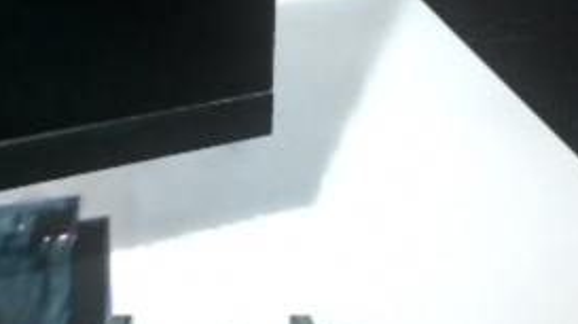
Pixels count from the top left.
**Estimate the distance between the camera and pixel (140, 119). Use cm.**
About 21.3 cm.

**Report the depth value at pixel (111, 286). Use cm.**
About 33.7 cm.

**Tell me the distance from the viewpoint to pixel (530, 11). Use cm.**
About 123.5 cm.

**Is pixel (225, 115) nearer the camera than pixel (47, 248), or is it the reverse?**
Pixel (225, 115).

